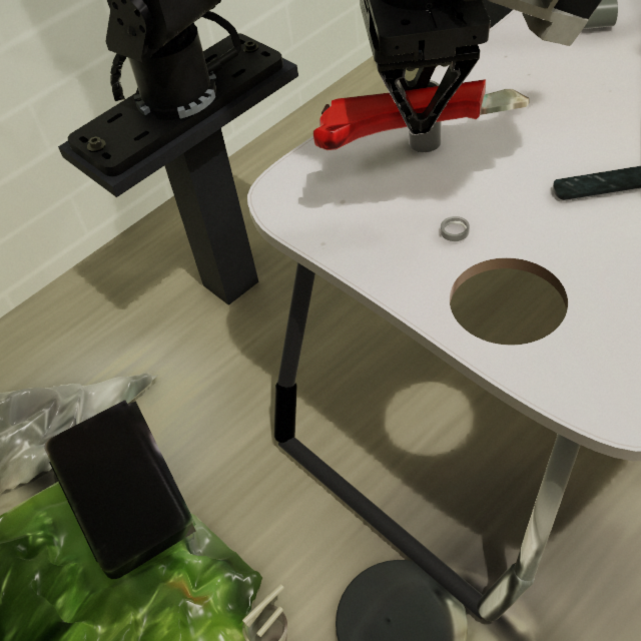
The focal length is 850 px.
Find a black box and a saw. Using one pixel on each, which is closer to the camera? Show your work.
Black box: pixel (108, 491), depth ≈ 72.7 cm
Saw: pixel (638, 173), depth ≈ 62.1 cm
Depths: 62.1 < 72.7
Closer: saw
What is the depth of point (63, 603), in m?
0.695
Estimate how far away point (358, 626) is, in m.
0.673
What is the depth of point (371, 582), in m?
0.694
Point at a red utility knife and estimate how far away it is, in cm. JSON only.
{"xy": [364, 109], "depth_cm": 58.0}
